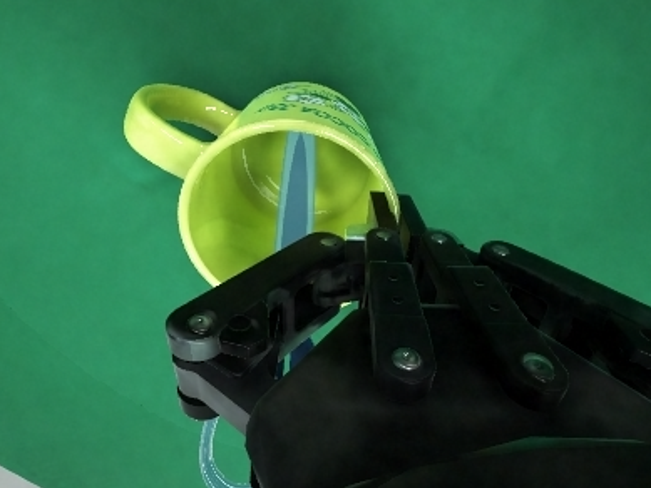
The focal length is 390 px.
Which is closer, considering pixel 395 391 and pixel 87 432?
pixel 395 391

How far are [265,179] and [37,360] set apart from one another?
27.9 centimetres

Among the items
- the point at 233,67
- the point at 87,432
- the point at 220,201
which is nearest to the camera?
the point at 220,201

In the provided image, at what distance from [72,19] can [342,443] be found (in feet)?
0.827

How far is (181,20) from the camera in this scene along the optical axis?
0.686 feet

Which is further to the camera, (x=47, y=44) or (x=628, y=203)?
(x=628, y=203)

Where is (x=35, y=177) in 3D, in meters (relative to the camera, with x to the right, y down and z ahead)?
(-0.188, -0.043, 0.252)

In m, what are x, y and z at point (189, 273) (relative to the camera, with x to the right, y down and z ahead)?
(-0.103, 0.023, 0.293)

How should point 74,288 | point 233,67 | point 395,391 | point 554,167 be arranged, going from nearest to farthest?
point 395,391
point 233,67
point 554,167
point 74,288

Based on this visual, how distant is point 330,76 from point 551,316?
0.177m

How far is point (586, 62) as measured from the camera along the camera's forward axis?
22.3cm

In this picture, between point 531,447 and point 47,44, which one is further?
point 47,44

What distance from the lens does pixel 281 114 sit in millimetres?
137

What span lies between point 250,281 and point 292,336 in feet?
0.077

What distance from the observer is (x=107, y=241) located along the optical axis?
0.278m

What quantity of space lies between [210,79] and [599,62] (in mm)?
226

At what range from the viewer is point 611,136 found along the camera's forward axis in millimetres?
245

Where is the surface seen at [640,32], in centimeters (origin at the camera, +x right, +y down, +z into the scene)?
(17.6, -11.8, 21.5)

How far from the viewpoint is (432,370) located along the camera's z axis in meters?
0.070

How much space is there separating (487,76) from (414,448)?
221 millimetres

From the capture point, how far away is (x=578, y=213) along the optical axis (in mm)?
273

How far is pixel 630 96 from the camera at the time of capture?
0.762 ft

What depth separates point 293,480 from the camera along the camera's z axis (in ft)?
0.193
